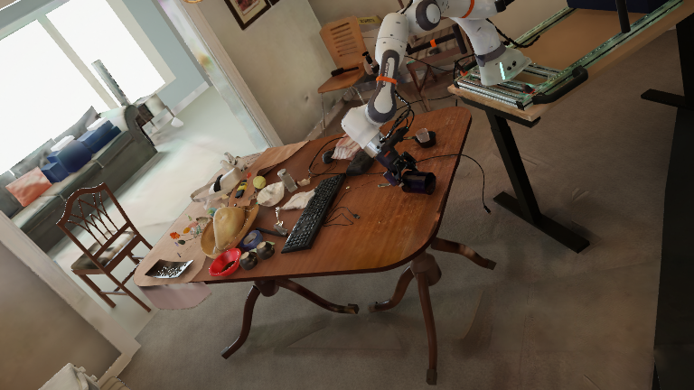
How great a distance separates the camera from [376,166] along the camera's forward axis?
85.65 inches

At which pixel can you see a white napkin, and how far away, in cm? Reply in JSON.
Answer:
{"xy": [302, 198], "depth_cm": 218.7}

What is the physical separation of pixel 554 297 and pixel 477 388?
21.06 inches

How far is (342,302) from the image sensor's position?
2839 mm

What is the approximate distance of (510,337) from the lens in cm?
218.2

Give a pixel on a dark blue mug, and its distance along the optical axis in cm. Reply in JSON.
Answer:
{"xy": [422, 185], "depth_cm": 177.2}

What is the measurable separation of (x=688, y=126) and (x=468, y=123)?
1382mm

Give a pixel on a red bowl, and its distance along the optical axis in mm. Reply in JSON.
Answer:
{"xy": [221, 262], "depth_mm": 2078}

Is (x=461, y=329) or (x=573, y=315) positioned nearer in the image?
(x=573, y=315)

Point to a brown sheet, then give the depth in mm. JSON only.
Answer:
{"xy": [269, 159], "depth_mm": 2750}

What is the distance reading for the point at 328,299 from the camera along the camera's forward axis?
114.77 inches

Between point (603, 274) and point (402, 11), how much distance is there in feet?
4.616

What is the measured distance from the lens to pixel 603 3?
2292 mm

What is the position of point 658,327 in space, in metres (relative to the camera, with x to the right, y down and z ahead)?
(1.158, 0.493, 1.901)

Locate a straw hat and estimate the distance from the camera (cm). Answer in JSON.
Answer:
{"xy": [230, 218], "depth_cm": 212.8}

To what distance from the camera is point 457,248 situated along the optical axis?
2350mm

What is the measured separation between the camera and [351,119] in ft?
5.876

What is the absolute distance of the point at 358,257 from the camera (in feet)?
5.673

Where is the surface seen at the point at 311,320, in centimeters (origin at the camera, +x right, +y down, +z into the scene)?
(-19.9, 69.7, 284.4)

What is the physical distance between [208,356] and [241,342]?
0.285 m

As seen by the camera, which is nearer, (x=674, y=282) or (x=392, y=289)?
(x=674, y=282)

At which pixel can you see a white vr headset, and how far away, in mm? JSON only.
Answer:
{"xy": [217, 190], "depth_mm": 2553}

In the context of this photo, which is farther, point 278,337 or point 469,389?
point 278,337
